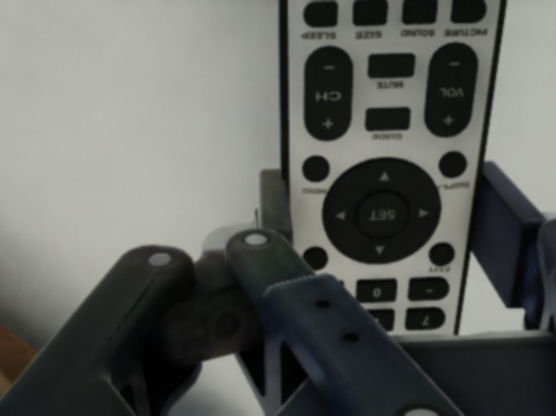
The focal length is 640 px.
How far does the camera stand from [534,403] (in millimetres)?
86

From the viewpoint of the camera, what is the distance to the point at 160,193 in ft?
0.78

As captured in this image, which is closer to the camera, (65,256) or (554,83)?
(554,83)

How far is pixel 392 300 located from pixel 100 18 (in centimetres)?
12.9

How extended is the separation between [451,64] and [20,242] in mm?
175

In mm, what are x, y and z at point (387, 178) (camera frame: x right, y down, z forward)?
(26, -7, 154)

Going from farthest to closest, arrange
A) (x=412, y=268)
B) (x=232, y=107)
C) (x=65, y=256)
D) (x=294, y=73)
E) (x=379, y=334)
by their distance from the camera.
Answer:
(x=65, y=256)
(x=232, y=107)
(x=412, y=268)
(x=294, y=73)
(x=379, y=334)

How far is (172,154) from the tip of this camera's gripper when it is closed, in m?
0.09

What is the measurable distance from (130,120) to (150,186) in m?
0.03

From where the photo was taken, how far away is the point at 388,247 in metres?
0.16

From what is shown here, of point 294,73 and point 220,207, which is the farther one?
point 220,207

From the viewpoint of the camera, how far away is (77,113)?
0.22 m

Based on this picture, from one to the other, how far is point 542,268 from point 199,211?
14.5 cm

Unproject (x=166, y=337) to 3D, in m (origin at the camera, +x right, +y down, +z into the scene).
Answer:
(-0.021, 0.024, 0.119)

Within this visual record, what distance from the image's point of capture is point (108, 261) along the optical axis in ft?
0.82

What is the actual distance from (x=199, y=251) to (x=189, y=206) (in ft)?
0.07

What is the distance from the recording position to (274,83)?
22.1 cm

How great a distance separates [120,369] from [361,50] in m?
0.09

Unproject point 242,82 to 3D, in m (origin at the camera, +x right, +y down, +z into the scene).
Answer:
(-0.012, -0.043, 0.220)

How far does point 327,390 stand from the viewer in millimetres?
84

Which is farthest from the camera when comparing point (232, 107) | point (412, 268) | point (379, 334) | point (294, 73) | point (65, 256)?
point (65, 256)

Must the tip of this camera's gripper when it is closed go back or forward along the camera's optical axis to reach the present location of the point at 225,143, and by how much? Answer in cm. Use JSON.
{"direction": "forward", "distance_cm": 5.7}

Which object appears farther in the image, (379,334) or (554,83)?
(554,83)

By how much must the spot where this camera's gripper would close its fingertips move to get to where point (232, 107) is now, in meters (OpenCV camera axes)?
(-0.041, -0.031, 0.051)

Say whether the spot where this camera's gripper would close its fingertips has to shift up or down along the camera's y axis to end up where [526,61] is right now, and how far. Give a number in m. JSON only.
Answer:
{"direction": "up", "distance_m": 0.046}

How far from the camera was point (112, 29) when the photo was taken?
0.21 m

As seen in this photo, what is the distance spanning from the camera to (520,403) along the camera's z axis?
0.09 m
